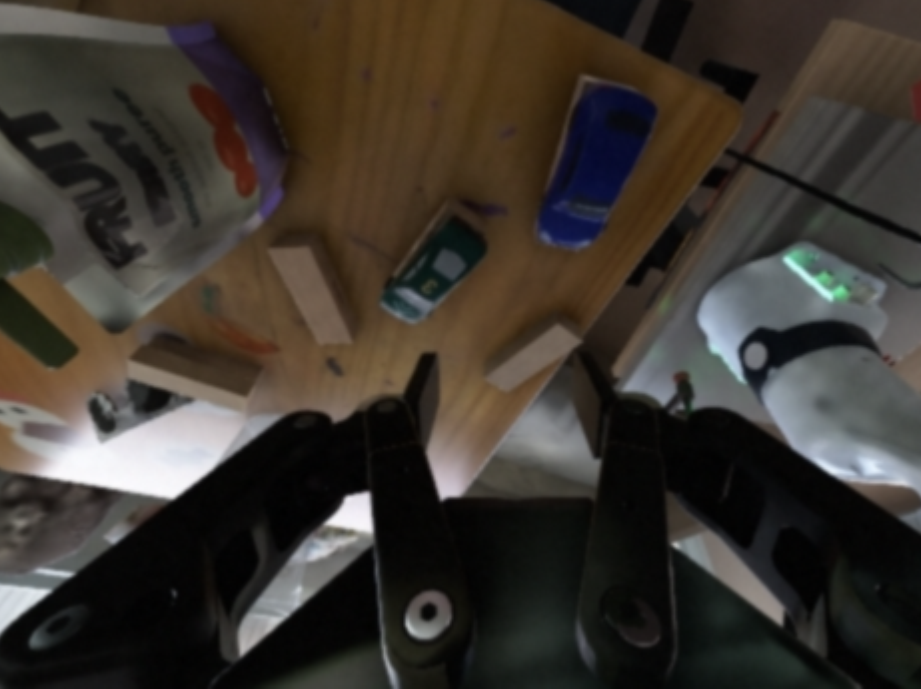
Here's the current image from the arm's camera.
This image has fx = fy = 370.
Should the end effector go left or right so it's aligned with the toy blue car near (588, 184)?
Right.
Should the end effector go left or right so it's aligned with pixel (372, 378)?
Left.
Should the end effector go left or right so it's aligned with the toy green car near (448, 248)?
Left.
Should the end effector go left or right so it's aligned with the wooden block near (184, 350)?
Left.
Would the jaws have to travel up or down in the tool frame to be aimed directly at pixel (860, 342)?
Down.
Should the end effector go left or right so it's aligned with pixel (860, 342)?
Right.
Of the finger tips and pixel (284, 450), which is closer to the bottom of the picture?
Pixel (284, 450).
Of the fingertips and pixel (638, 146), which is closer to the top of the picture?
Pixel (638, 146).
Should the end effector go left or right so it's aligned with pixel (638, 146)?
Right.
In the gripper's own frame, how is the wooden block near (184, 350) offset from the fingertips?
Left: 23.5 cm, down: 4.4 cm, forward: 12.1 cm.
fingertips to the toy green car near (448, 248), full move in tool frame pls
Left: 2.7 cm, up: 4.0 cm, forward: 5.4 cm.
